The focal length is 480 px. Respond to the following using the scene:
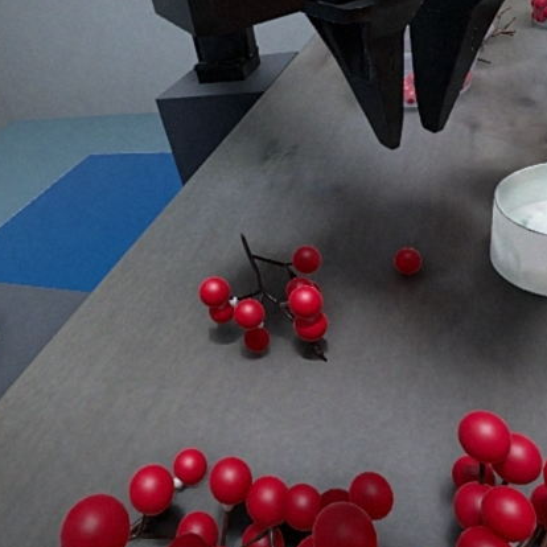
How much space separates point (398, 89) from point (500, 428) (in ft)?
0.414

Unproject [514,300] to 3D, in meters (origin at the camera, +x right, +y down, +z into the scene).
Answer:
(0.108, 0.012, 0.219)

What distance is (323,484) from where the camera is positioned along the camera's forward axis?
6.68 inches

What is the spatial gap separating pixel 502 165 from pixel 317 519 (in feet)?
0.883

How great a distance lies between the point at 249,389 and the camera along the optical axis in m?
0.205

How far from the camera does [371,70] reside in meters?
0.177

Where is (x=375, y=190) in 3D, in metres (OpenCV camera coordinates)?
(0.066, -0.054, 0.308)

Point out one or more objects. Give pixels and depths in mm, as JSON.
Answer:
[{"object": "brown stem berry spray", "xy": [222, 308], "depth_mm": 213}]

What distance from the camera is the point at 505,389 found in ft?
0.611

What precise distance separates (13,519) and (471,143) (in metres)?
0.335

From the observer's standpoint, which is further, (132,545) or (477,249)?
(477,249)

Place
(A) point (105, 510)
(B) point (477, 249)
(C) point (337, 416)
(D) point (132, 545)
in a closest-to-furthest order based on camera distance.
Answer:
(A) point (105, 510), (D) point (132, 545), (C) point (337, 416), (B) point (477, 249)

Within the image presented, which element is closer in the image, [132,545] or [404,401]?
[132,545]

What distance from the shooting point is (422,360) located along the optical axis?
0.663 feet

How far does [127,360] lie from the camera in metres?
0.229

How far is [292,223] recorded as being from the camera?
0.295m

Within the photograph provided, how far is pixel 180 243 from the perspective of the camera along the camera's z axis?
0.299m

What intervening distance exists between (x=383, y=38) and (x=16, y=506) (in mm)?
217
